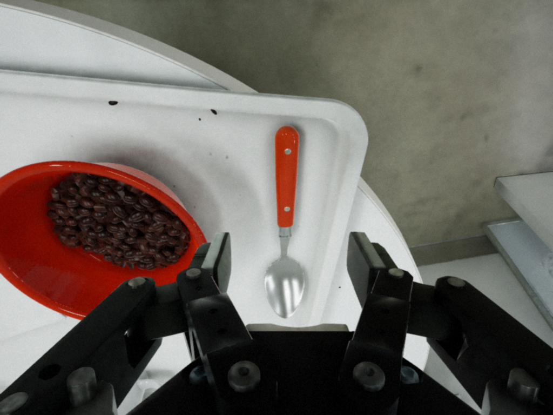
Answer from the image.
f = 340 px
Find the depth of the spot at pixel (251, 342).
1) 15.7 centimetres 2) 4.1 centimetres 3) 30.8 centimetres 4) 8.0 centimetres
4
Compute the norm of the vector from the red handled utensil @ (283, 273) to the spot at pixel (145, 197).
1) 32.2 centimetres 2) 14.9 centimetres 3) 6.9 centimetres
2
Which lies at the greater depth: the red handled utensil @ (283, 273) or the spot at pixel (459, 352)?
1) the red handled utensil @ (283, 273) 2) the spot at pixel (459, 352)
1
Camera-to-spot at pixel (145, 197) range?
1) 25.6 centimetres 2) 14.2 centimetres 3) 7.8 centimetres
1
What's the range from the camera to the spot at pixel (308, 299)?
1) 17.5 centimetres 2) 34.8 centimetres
2
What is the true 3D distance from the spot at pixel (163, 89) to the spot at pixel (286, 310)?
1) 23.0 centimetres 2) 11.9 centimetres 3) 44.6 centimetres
1
